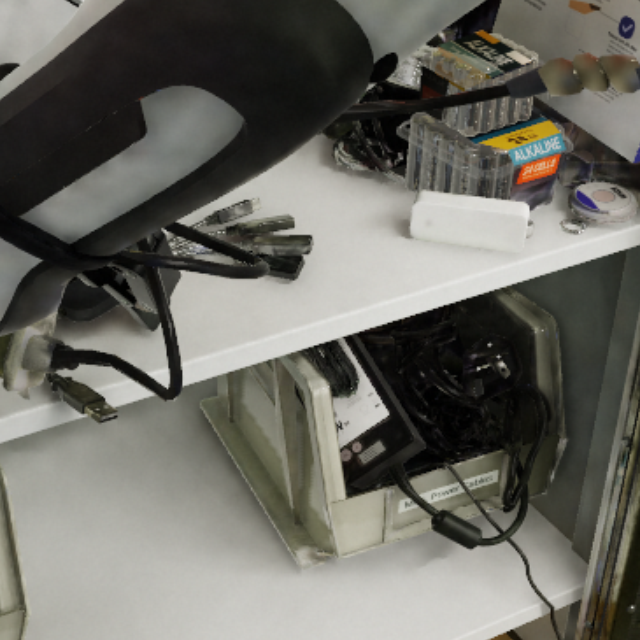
Estimate depth: the grey bin at (288, 474). [mm]
=> Maybe 1096 millimeters.
Estimate depth: the point at (246, 302). [mm]
=> Maybe 816 millimeters.
Estimate depth: the point at (127, 342). [mm]
=> Maybe 777 millimeters.
Estimate depth: the point at (316, 14). [mm]
=> Maybe 343 millimeters.
Estimate depth: the small white box at (465, 230). [mm]
=> Maybe 870 millimeters.
Estimate depth: the point at (288, 551). [mm]
=> Maybe 1108 millimeters.
